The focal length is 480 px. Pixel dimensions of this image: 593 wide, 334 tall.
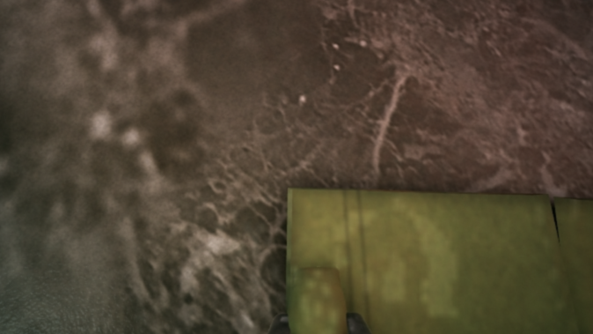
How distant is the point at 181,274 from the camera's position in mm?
131

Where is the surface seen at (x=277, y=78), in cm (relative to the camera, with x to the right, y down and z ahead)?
(-0.6, -2.8, 15.2)

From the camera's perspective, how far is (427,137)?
0.14 m

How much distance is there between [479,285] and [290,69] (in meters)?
0.08

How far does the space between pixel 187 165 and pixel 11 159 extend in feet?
0.17

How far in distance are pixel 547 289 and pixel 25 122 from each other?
0.16 metres

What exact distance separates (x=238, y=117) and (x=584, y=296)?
0.352 feet

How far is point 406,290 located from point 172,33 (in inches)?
4.26

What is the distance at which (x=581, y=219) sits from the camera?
0.13 m

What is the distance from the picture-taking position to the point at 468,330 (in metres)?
0.12

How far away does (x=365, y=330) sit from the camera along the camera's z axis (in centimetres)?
9.1

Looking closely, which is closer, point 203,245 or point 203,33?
point 203,245

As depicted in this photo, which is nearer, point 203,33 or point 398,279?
point 398,279

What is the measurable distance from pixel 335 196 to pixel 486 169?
0.161 feet

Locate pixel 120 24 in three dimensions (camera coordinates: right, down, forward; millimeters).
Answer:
(-59, -47, 158)

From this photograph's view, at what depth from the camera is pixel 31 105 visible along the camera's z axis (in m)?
0.15

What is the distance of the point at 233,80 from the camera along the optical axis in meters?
0.15

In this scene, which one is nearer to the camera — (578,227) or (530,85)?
(578,227)

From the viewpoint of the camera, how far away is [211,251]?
0.437ft

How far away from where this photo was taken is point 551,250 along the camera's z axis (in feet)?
0.42

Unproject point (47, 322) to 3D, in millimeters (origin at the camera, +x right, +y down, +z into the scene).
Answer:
(-66, 41, 127)
